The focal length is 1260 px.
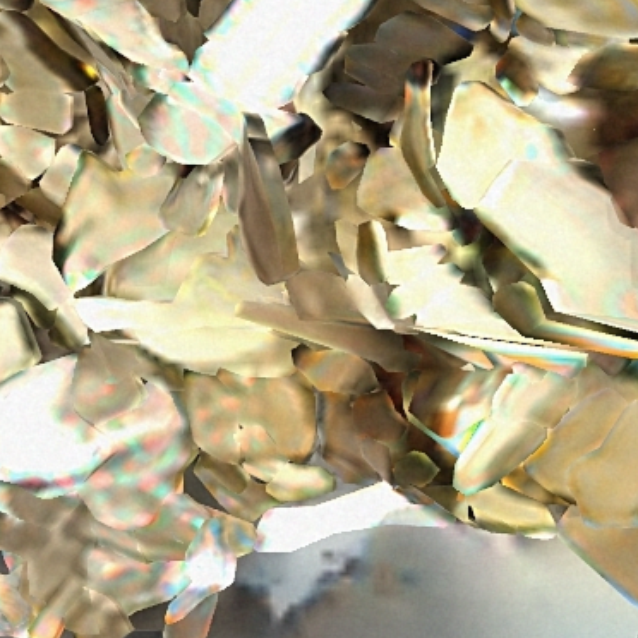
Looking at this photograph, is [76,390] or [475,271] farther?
[76,390]

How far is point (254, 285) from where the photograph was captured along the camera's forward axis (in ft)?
0.699

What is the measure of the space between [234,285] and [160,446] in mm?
41

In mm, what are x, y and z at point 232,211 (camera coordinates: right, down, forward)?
(-14, -17, 200)

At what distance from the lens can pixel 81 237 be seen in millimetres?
221

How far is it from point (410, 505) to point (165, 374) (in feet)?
0.172

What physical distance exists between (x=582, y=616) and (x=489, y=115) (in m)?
0.103

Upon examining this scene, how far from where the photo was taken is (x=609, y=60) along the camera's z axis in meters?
0.182

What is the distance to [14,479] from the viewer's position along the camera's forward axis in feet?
0.773

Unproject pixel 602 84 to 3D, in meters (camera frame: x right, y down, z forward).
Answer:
(0.041, -0.034, 0.182)

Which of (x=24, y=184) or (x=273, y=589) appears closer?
(x=24, y=184)

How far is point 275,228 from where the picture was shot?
0.590 feet

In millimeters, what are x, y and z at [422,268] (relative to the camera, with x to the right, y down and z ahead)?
(16, -8, 191)

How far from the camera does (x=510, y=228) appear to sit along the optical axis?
0.192 meters

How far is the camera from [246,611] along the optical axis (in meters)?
0.245

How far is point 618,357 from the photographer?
0.216 m

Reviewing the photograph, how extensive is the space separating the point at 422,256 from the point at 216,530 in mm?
76

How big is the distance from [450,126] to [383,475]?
0.072m

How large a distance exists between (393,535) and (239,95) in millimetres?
97

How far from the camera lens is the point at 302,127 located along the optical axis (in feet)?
0.609
